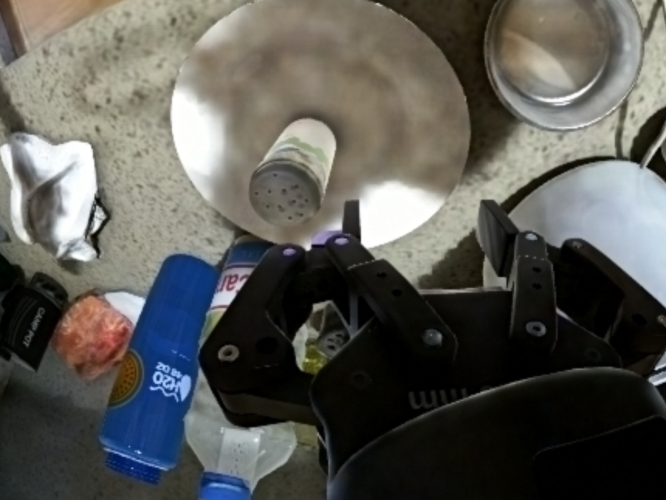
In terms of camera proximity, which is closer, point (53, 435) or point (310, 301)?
point (310, 301)

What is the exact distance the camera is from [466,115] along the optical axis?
0.710 ft

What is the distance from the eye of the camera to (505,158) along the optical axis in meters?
0.278

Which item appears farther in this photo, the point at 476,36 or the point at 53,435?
the point at 53,435

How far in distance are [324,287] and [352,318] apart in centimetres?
2.0

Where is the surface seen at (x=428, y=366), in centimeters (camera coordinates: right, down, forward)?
(2.0, 2.5, 7.1)

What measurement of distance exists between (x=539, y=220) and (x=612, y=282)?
0.620ft

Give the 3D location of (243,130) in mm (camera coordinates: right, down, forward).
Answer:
(-77, -101, 281)

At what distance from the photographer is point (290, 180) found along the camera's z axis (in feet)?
0.642

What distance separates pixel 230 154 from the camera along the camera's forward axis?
0.941 ft

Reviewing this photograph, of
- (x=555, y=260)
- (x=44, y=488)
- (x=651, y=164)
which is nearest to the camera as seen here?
(x=555, y=260)

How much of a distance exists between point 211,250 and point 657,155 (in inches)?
20.47

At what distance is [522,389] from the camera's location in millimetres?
39

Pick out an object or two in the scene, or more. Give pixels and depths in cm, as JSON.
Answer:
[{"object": "metal bowl", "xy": [573, 17], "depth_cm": 17.2}, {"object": "white cloth", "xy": [65, 226], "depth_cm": 33.2}]

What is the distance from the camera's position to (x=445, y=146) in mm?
246

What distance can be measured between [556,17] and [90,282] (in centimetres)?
73.1

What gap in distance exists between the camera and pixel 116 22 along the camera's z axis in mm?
211

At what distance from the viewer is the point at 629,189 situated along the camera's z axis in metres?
0.204
